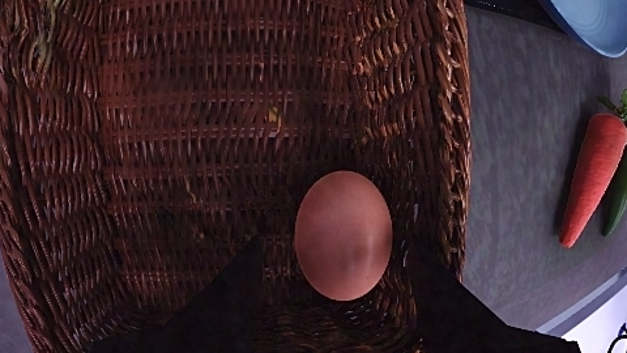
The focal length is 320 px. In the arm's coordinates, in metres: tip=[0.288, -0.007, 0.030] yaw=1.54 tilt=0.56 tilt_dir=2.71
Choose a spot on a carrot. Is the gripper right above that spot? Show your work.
Carrot: at (604, 127)
Where the gripper would land: (322, 224)
Gap right in the image ≈ 0.238 m
Gap up in the image ≈ 0.069 m
Image right, in the arm's axes = (cos(yaw), sin(yaw)) = (cos(1.54), sin(1.54)) = (0.031, 1.000)
Image up, in the arm's axes = (-sin(yaw), cos(yaw)) = (-1.000, 0.031)
Move = gap right · image right + gap up · image up = 0.238 · (0.031, 1.000) + 0.069 · (-1.000, 0.031) = (-0.062, 0.240) m
New position = tip + move = (0.288, -0.007) + (-0.062, 0.240) = (0.226, 0.233) m
Length of the move = √((-0.062)² + 0.240²) = 0.248 m
Lined up (within 0.02 m)? 0.248 ≥ 0.02, so no
